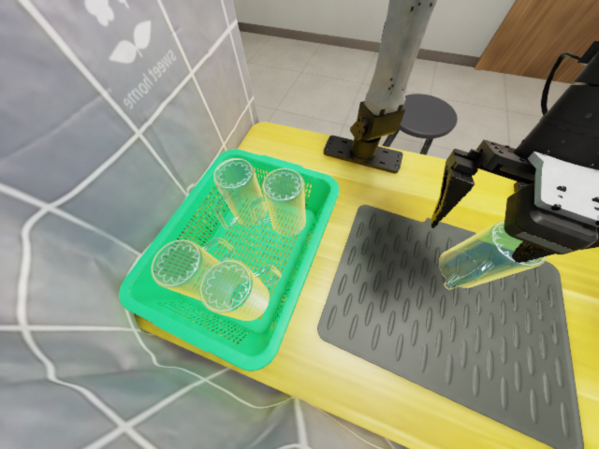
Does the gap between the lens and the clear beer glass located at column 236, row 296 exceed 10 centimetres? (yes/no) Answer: Yes
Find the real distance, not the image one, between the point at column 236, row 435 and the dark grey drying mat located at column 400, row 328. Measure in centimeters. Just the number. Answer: 29.1
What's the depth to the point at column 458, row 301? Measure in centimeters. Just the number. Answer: 39.4
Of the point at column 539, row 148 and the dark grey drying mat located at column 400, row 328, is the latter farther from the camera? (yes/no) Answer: Yes
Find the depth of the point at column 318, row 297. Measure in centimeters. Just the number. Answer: 40.8
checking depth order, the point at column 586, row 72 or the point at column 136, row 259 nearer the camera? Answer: point at column 586, row 72
